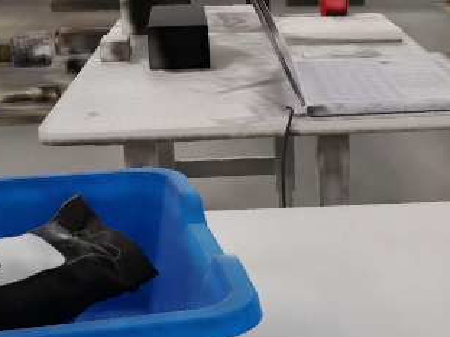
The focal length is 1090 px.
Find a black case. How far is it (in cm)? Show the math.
Pixel: (183, 44)
Edge pixels: (147, 38), (208, 35)
Size in the image = √((208 - 147)² + (38 - 35)²) = 61 px
Actual size ≈ 9.7 cm
Distance = focal length × actual size / size in the image = 1090 × 9.7 / 61 = 173.3 cm
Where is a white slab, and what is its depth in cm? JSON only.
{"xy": [350, 29], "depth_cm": 202.0}
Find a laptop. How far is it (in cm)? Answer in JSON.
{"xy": [363, 94], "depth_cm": 144.9}
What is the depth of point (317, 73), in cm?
161.7
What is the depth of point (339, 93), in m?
1.46
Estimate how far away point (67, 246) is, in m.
0.54
